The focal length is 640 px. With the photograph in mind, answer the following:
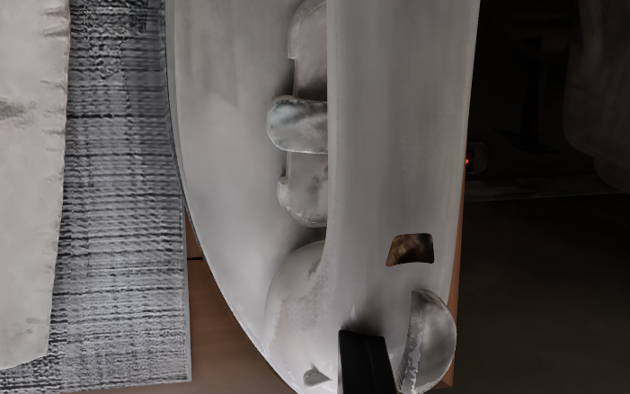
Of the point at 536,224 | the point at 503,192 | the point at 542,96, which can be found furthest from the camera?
the point at 503,192

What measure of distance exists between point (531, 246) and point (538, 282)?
0.105m

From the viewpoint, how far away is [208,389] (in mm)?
295

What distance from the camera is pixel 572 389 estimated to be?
0.466m

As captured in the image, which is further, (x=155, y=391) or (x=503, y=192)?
(x=503, y=192)

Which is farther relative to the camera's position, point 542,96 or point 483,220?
point 483,220

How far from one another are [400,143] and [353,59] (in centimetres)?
2.1

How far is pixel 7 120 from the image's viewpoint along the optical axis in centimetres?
24.3

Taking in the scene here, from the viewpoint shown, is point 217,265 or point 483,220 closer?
point 217,265

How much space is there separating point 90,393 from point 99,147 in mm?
112

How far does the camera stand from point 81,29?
0.242 metres

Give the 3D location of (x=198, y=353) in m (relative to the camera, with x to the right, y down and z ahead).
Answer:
(-0.053, 0.071, 0.289)

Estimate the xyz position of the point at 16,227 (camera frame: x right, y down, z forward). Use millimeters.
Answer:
(-120, 12, 255)

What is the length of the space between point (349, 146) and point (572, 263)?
61.3 centimetres

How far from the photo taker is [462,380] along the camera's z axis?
0.475 m

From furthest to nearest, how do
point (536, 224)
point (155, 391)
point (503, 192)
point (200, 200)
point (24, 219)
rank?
point (503, 192)
point (536, 224)
point (155, 391)
point (24, 219)
point (200, 200)

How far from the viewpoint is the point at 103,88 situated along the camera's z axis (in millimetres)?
250

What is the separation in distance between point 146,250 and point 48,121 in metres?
0.066

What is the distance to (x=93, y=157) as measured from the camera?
0.843 ft

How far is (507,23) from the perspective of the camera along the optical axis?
714mm

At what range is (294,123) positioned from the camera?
204 millimetres

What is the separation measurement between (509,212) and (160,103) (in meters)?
0.685

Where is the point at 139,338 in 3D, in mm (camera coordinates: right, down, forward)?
(-77, 62, 280)
